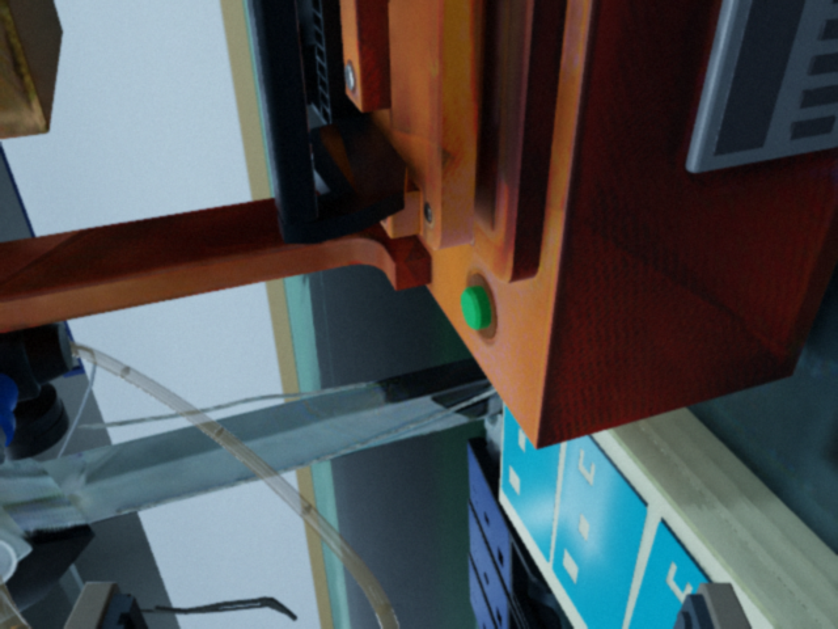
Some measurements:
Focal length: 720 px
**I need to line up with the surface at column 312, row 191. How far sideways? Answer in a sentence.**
Seen from the wrist camera, the surface at column 312, row 191 is offset from the fingertips by 1.0 inches left.

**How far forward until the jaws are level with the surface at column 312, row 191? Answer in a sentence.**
The axial distance from the jaws to the surface at column 312, row 191 is 3.5 inches.

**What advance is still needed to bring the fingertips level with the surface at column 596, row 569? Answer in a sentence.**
Looking down the gripper's axis, the fingertips are behind the surface at column 596, row 569 by 5.9 inches.

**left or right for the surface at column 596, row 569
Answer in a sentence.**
Relative to the gripper, the surface at column 596, row 569 is on the right.

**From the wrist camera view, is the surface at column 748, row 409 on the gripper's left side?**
no

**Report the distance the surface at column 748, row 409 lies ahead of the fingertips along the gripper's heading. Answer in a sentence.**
The fingertips would come level with the surface at column 748, row 409 after a forward move of 6.4 inches.

